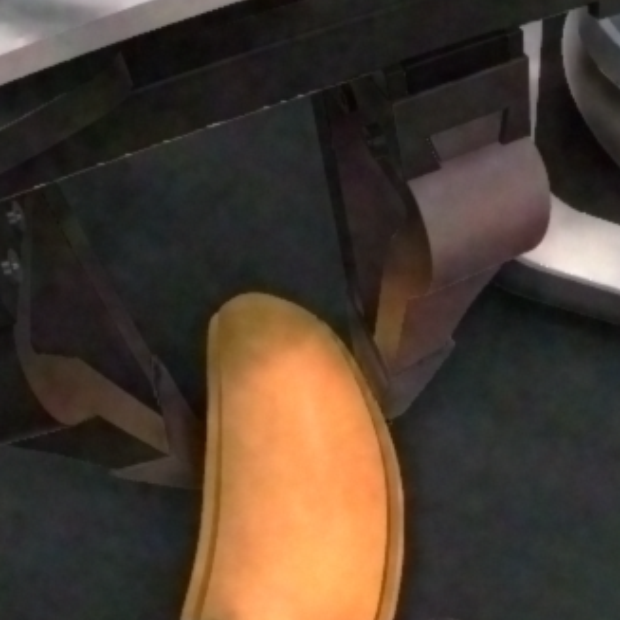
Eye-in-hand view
From the camera's point of view, is the spot at (192, 289) or the spot at (503, 258) farther away?
Options: the spot at (503, 258) | the spot at (192, 289)
the spot at (192, 289)

What is the depth value of the spot at (499, 327)?
Options: 91 mm | 182 mm
182 mm

Is the spot at (399, 545) more than 200 mm from where the picture was taken?
Options: No | Yes
No

Quick one: depth of the spot at (512, 440)?
Options: 76 mm | 167 mm
167 mm

How big is the depth gap between the spot at (325, 564) and the spot at (315, 44)?
Options: 39 mm | 26 mm | 58 mm | 86 mm
39 mm

Can you estimate how far the spot at (315, 44) is from the spot at (503, 258)?
Options: 22 mm | 40 mm | 12 mm
40 mm

